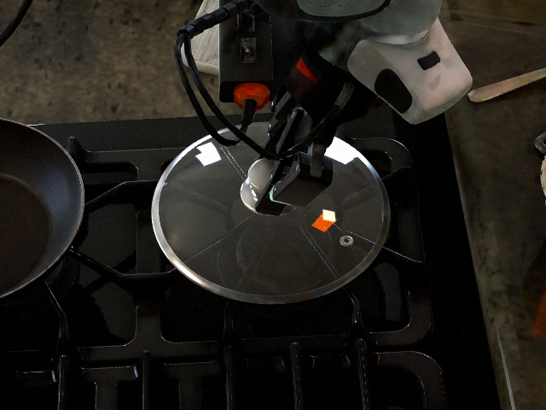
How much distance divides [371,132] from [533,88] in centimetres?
23.3

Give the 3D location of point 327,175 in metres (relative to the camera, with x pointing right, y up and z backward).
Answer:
(0.040, 0.022, -1.216)

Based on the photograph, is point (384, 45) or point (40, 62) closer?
point (384, 45)

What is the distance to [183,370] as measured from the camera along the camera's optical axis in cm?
129.1

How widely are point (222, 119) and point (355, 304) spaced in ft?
0.938

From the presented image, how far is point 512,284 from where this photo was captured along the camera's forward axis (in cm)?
116.3

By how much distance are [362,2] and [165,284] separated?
13.71 inches

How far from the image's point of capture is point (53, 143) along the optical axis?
135.9 centimetres

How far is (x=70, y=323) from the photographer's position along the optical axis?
4.459 feet

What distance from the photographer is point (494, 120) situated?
1.267 metres

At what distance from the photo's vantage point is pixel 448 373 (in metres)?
1.317

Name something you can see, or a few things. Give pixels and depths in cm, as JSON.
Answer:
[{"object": "long thin utensil", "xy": [490, 90], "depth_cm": 128.3}, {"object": "stove grate", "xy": [214, 374], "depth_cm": 128.7}]

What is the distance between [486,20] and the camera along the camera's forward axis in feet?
4.398

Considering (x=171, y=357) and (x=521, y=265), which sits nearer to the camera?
(x=521, y=265)

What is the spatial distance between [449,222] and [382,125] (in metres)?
0.127

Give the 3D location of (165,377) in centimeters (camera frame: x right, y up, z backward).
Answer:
(-8.4, -13.4, -128.7)

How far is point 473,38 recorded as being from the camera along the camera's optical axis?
1.327 metres

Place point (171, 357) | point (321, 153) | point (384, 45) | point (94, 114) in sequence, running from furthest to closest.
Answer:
point (94, 114)
point (171, 357)
point (321, 153)
point (384, 45)
